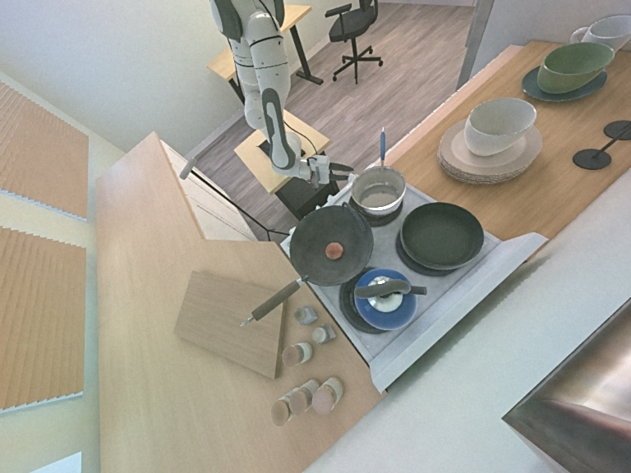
Operator: Camera distance of the dark pan @ column 427, row 224?
Robot: About 23.9 inches.
Operator: How far is the spot at column 87, row 216 from the green bowl @ column 574, row 62?
Robot: The distance is about 104.3 inches.
Operator: When you look at this picture and think about how far things are from the camera, which would you say is nearer, the spot at column 178, row 245 or the silver metal pot @ column 380, row 199?
Robot: The silver metal pot @ column 380, row 199 is in front.
Operator: How far is the spot at column 118, row 282 from where the picture was taken?
Robot: The spot at column 118, row 282 sits about 39.9 inches away.
